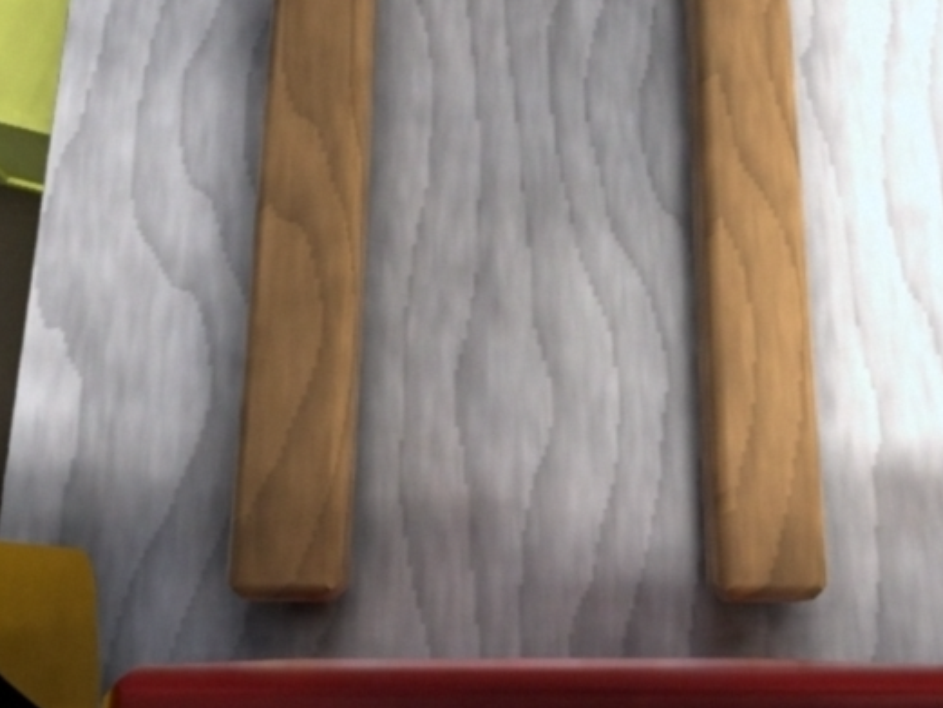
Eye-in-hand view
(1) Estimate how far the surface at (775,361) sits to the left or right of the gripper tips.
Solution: 0.8 inches right
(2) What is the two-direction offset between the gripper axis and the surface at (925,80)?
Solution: 1.6 inches right; 1.7 inches up
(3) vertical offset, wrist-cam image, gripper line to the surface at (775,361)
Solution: 0.7 inches up
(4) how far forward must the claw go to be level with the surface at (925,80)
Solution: ~1.6 inches
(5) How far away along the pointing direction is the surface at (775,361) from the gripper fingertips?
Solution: ~0.6 inches
